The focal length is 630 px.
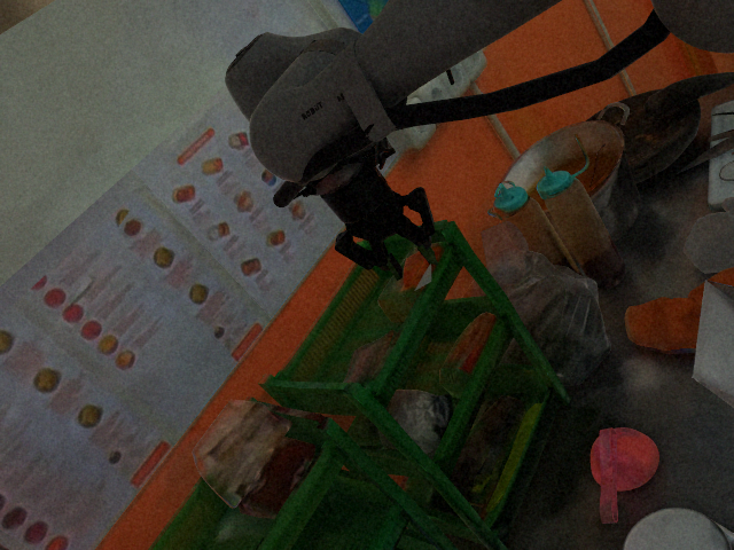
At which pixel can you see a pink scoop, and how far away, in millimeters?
(614, 458), 835 millimeters

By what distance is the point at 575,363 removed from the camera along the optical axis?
994mm

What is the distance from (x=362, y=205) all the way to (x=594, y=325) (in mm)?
474

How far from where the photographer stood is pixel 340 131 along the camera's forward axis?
56.5 centimetres

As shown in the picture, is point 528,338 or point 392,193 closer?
point 392,193

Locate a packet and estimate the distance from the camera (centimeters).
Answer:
[254,437], 78.3 centimeters

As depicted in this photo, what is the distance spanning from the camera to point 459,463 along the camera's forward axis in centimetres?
99.4

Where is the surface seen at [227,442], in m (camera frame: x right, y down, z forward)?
(-0.174, 0.209, 0.790)

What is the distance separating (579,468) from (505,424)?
13.4 centimetres

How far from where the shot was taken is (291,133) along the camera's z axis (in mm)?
577

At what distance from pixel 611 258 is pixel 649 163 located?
27.8 centimetres

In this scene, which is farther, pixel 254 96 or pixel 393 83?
pixel 254 96

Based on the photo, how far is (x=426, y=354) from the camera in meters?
1.040

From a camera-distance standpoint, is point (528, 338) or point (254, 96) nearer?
point (254, 96)

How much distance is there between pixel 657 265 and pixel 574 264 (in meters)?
0.142

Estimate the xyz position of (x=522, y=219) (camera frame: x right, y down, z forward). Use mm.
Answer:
(274, -98, 1117)

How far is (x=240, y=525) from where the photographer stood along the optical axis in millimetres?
767

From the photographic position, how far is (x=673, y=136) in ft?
4.264

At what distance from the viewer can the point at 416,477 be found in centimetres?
83.8
